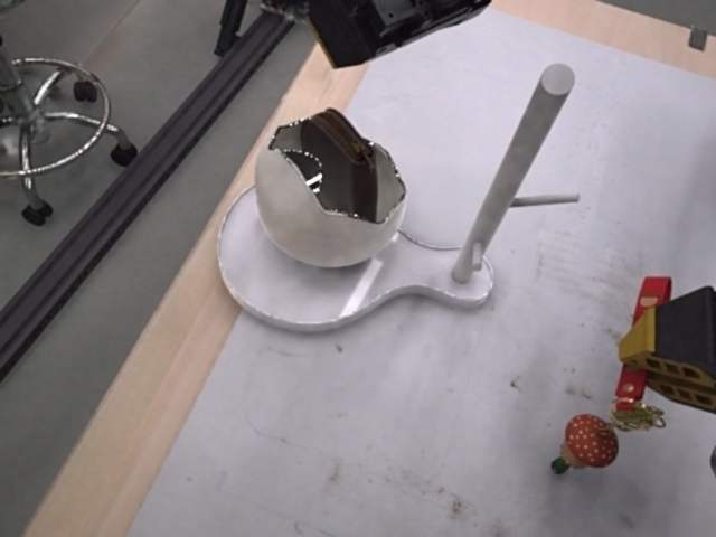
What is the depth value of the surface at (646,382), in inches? 16.0
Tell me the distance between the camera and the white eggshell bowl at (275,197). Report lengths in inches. 19.7
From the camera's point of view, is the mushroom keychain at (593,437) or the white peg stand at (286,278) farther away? white peg stand
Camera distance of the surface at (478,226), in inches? 19.4
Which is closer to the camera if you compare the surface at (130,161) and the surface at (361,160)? surface at (361,160)
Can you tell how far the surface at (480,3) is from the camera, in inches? 13.9
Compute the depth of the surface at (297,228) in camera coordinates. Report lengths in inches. 19.4
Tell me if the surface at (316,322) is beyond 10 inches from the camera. yes
